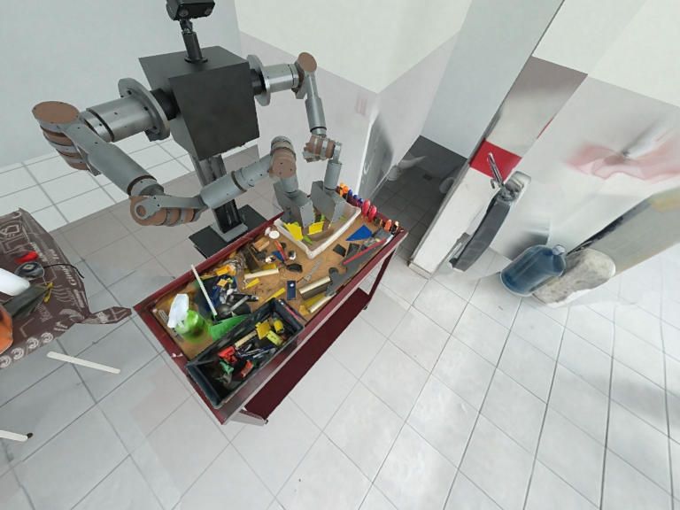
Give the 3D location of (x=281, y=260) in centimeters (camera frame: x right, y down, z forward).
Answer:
(-24.7, 2.4, 103.7)

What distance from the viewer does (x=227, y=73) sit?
0.839 metres

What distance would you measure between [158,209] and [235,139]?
1.967 ft

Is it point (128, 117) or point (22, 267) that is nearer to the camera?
point (128, 117)

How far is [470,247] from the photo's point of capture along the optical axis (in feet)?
5.353

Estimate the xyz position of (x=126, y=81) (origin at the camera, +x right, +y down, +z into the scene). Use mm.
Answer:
(-625, -506, 723)

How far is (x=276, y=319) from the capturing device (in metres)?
0.845

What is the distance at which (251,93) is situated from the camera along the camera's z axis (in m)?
0.944

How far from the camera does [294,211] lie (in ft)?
2.423

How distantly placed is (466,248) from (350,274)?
1.045 metres

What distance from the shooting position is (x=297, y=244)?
42.94 inches

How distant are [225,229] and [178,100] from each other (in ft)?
3.079

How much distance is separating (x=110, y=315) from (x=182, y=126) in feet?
2.671

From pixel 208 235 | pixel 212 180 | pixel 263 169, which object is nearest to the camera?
pixel 263 169

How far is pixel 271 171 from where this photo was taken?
57.9 centimetres

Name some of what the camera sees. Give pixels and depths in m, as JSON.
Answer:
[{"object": "green spray bottle", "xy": [191, 333], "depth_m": 0.742}, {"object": "water bottle", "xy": [543, 271], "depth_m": 1.866}, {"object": "black tool box", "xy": [218, 392], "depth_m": 0.690}, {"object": "dark grey curved panel", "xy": [491, 230], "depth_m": 1.452}]

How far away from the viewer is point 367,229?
1.197m

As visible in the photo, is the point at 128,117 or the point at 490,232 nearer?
the point at 128,117
